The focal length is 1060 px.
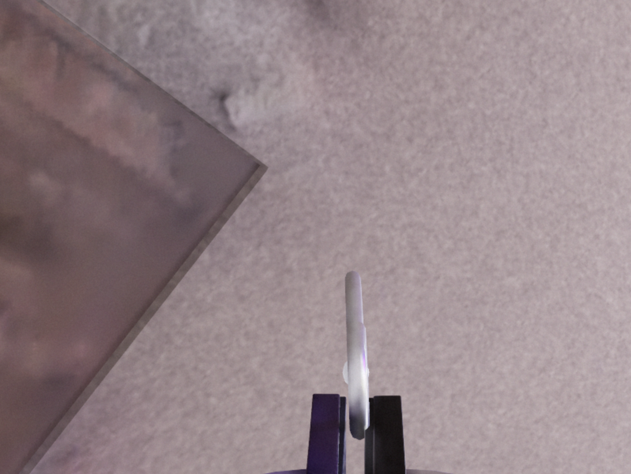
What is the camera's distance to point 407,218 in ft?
4.68

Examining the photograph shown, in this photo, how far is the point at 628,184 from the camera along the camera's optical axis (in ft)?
5.29

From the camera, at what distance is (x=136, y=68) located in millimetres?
1149

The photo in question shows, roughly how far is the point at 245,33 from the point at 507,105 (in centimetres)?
41.7

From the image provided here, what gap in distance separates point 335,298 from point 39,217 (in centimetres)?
42.6

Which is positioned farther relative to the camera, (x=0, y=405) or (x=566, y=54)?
(x=566, y=54)

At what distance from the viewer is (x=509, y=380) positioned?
168.3 cm

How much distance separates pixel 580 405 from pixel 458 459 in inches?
9.96

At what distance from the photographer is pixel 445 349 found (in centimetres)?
157.9

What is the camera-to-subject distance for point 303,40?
1229 mm

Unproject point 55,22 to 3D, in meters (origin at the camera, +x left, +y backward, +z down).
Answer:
(0.266, -1.092, -0.219)

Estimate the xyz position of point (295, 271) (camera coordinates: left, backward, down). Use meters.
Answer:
(0.025, -1.377, 0.044)

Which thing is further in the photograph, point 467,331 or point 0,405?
point 467,331

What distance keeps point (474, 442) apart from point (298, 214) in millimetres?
588

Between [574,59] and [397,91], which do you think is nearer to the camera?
[397,91]

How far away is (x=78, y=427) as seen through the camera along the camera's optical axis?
4.341 ft

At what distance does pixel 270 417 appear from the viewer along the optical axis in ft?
4.82
